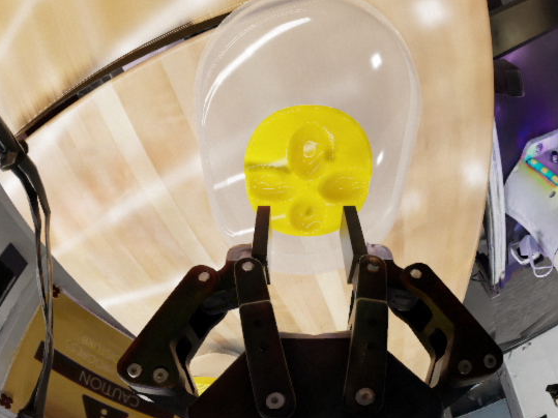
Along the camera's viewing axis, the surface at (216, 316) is 12.1 centimeters out.
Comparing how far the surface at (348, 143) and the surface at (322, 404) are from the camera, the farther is the surface at (348, 143).
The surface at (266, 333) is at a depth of 8.7 centimeters.
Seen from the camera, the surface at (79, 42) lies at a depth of 16.9 centimeters.
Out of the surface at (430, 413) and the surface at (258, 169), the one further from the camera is the surface at (258, 169).
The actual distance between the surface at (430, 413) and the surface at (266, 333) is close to 6.0 centimeters.
